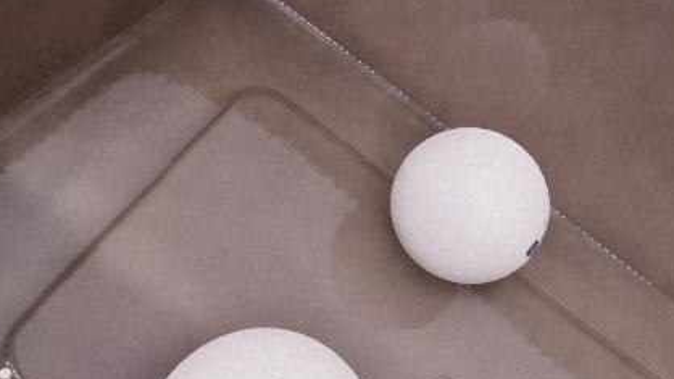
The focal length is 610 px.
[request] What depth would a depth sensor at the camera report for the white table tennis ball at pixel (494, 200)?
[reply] I'd say 0.140 m.
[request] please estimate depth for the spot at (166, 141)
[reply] It's roughly 0.151 m from the lens.
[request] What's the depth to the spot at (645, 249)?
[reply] Approximately 0.204 m.
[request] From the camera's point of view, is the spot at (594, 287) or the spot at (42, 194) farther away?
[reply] Farther: the spot at (594, 287)
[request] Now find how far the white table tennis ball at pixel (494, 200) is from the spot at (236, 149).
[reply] They're about 0.066 m apart.
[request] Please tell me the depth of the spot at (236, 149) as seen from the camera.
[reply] The depth is 0.158 m.
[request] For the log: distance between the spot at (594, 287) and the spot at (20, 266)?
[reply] 0.165 m
